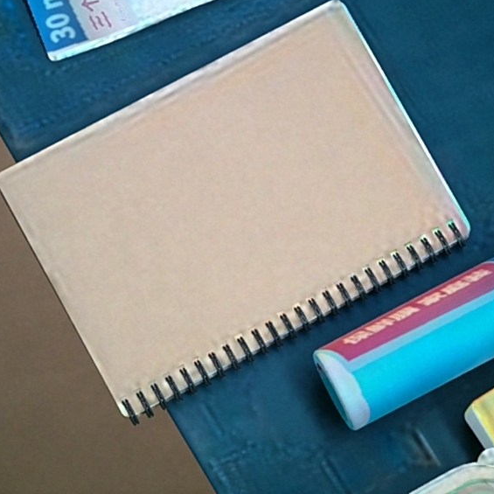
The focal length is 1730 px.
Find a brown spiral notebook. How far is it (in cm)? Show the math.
Pixel: (126, 235)
Edge pixels: (60, 303), (407, 114)
Size in the image = sqrt((407 - 60)^2 + (303 - 114)^2) = 395 px
Real size: about 21.1 cm
Depth = focal length * real size / size in the image = 1730 * 21.1 / 395 = 92.4 cm
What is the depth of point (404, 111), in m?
0.93
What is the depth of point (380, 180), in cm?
92.2
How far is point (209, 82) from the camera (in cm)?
93.7
